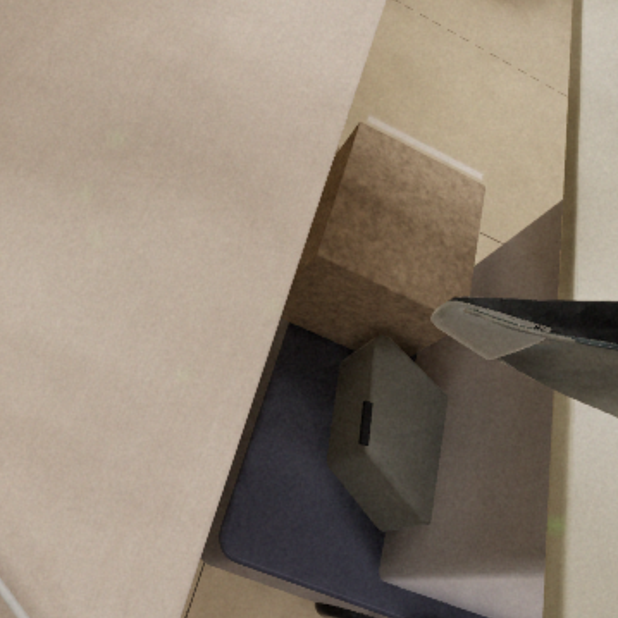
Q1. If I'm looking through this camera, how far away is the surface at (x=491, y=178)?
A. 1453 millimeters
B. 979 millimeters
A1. A.

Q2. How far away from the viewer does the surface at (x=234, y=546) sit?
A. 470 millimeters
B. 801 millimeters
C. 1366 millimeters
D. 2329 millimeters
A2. B.

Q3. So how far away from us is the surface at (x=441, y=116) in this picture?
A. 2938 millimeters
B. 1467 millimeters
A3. B.

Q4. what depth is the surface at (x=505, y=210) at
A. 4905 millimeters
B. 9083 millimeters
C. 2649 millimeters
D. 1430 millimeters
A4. D.

